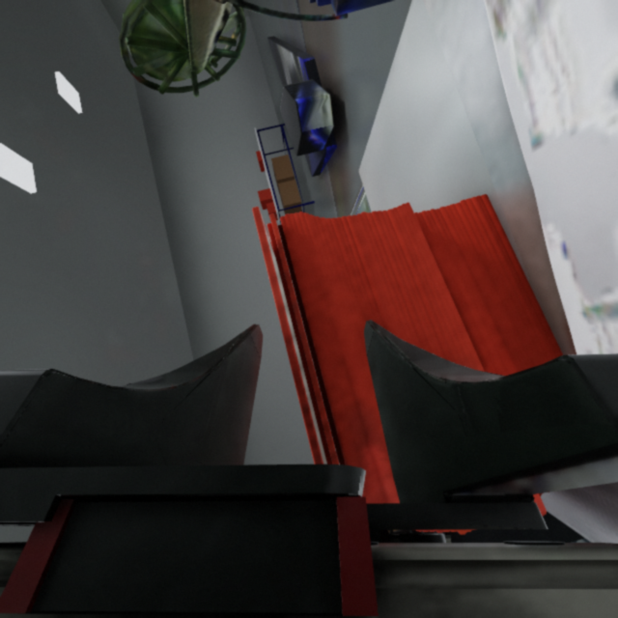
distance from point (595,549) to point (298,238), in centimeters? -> 21.5 centimeters
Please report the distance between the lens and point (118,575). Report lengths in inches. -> 0.9 inches
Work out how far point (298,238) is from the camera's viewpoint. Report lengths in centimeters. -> 22.3 centimeters
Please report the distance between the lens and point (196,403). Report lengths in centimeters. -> 7.6 centimeters
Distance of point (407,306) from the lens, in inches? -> 7.9 inches
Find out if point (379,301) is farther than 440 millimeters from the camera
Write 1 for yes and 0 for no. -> 0
